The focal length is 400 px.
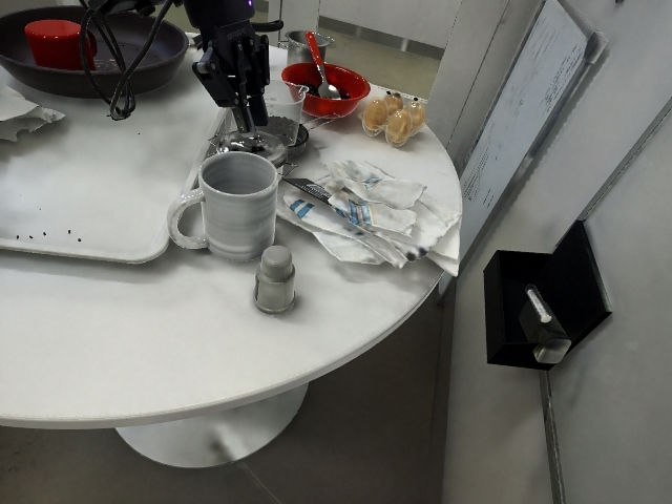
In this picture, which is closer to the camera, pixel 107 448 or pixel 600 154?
pixel 600 154

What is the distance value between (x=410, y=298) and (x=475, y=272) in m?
0.837

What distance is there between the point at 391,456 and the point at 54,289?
3.049ft

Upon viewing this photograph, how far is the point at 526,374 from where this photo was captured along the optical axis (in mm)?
706

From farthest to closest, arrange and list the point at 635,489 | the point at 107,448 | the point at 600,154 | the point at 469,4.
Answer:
the point at 469,4
the point at 107,448
the point at 600,154
the point at 635,489

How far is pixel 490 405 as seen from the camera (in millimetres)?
812

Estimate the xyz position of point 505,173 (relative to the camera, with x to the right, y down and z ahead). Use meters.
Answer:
(0.475, -0.219, 1.110)

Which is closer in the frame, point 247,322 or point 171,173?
point 247,322

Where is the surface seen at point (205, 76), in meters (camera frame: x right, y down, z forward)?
(-0.146, -0.196, 0.441)

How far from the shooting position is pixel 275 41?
1.868 metres

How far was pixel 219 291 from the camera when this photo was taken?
1.382 ft

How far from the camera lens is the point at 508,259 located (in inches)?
28.25

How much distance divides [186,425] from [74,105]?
0.770 m

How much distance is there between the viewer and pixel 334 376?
3.867ft

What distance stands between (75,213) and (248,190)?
7.87 inches

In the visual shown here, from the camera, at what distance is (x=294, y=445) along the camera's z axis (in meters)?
1.026

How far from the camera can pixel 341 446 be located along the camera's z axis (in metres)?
1.043
